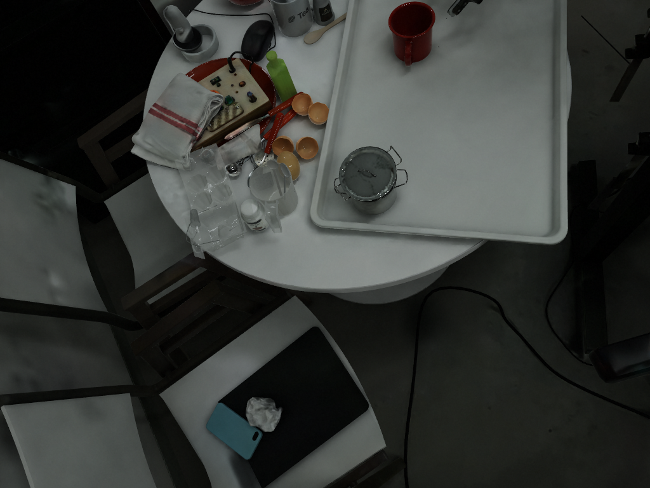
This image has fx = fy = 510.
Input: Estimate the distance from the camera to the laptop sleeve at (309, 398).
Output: 1.176 m
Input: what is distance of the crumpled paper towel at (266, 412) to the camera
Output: 1.165 m
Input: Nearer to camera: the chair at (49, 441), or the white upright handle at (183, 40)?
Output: the chair
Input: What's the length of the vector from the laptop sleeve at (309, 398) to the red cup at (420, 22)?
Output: 0.856 m
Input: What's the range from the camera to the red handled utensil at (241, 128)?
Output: 1.051 m
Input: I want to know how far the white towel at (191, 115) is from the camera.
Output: 1.032 m
